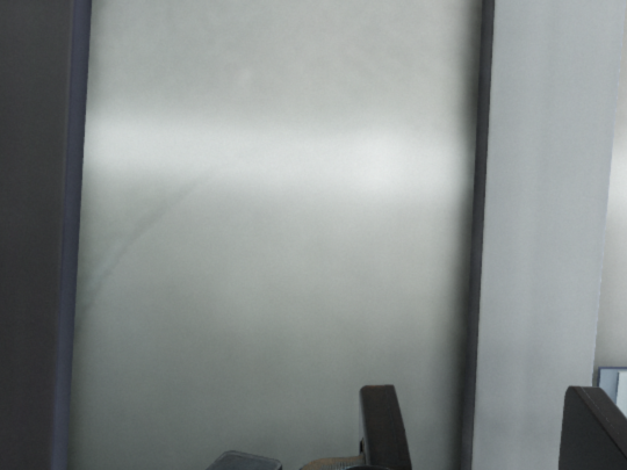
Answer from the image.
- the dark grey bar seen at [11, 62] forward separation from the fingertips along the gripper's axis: 0.022 metres
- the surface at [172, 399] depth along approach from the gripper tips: 0.036 metres
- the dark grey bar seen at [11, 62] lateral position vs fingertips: Left 0.097 metres
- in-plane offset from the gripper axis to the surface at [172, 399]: Left 0.069 metres, down 0.011 metres
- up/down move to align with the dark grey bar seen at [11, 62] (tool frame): Up 0.072 metres
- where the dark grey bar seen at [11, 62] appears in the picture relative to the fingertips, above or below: Above
